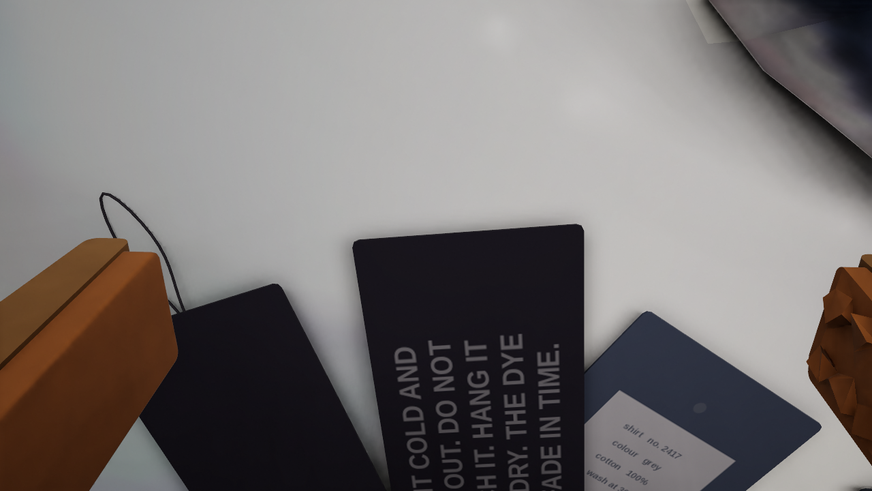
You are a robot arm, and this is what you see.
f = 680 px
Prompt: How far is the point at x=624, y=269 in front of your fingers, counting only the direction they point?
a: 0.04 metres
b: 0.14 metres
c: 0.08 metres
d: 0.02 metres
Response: c

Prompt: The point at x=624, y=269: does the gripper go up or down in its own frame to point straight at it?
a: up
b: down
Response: b

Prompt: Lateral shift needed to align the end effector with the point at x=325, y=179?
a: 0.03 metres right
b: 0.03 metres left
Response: b

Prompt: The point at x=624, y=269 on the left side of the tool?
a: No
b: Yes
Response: a

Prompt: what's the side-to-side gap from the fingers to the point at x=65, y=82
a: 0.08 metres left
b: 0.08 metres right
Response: a

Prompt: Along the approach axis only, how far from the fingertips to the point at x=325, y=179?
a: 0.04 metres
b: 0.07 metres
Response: b

